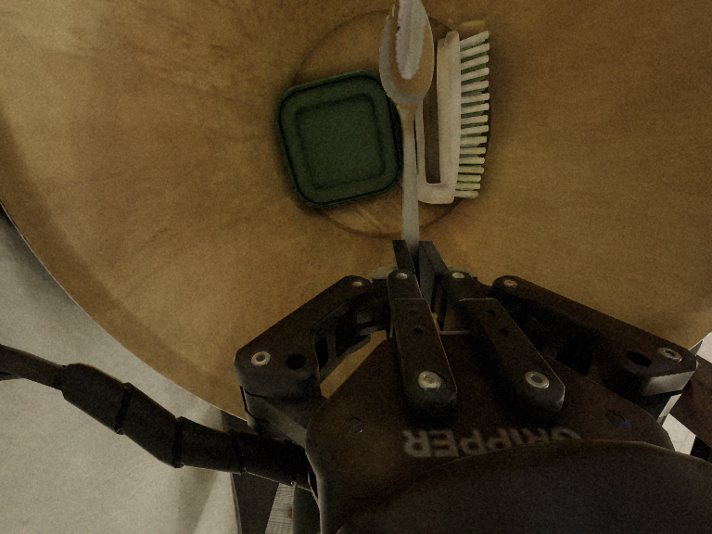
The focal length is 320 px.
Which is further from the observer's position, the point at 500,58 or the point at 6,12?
the point at 500,58

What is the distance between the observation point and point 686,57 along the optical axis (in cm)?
14.4

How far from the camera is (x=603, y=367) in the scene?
9.1 cm

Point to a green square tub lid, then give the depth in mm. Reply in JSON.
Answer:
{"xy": [360, 138], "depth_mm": 233}

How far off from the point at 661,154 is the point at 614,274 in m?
0.06

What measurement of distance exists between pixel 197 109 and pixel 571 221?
0.23 meters

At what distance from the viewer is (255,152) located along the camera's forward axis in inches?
8.48

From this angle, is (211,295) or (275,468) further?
(211,295)

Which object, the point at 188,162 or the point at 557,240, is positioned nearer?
the point at 188,162

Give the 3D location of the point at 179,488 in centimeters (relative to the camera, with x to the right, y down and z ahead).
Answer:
(-14.6, 18.3, 26.1)

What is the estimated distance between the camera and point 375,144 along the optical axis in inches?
9.26

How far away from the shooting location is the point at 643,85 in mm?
160

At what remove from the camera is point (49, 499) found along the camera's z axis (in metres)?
0.14

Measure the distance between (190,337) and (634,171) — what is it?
0.800 ft

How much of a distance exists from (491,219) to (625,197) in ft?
0.25

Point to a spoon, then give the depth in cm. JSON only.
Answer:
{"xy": [400, 75], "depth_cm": 17.9}

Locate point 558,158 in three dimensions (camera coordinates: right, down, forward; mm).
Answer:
(129, -69, 201)

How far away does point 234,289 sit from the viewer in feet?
0.60

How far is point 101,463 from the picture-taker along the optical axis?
17.4 cm
